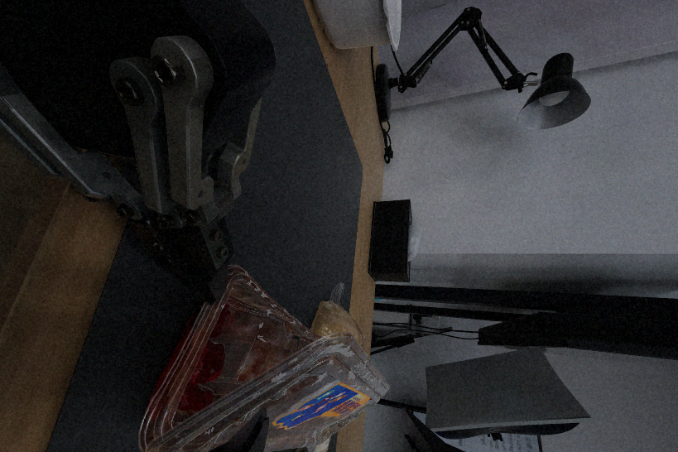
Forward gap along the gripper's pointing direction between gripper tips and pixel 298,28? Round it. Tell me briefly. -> About 0.19 m.
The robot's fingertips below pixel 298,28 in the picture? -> Yes.
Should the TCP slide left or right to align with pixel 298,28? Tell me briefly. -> Looks like left.
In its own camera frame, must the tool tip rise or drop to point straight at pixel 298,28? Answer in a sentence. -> Move up in the image.
